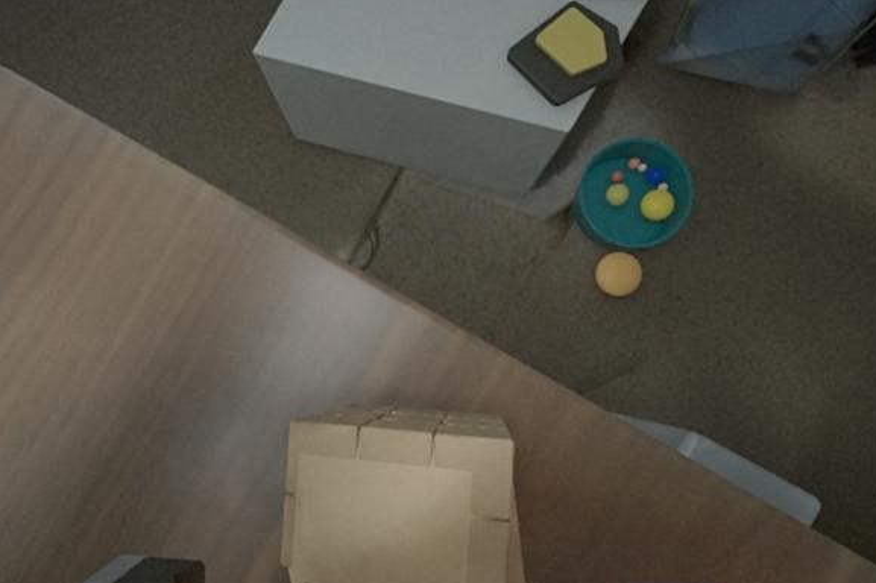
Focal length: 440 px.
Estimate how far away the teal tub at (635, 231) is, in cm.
95.6
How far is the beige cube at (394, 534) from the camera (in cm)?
10.6
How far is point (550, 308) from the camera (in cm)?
101.8
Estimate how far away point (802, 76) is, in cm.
88.2
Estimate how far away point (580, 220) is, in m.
0.994
